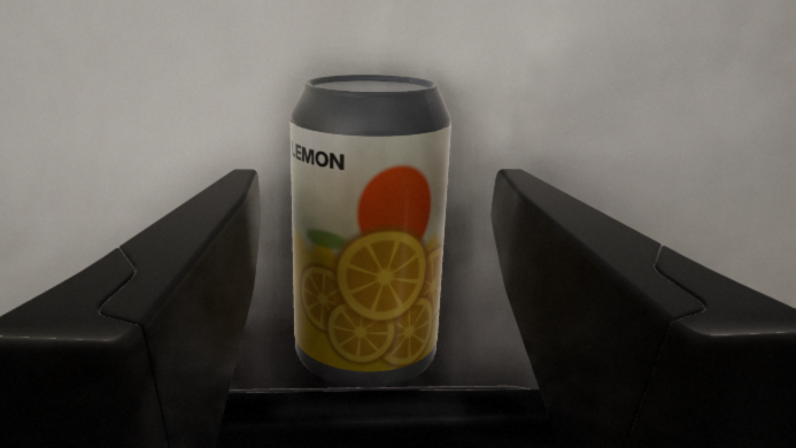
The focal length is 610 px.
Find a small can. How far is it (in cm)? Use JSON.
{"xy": [362, 179], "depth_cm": 9.7}
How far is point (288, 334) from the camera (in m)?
0.138
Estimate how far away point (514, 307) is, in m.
0.100
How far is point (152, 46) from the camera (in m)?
0.117
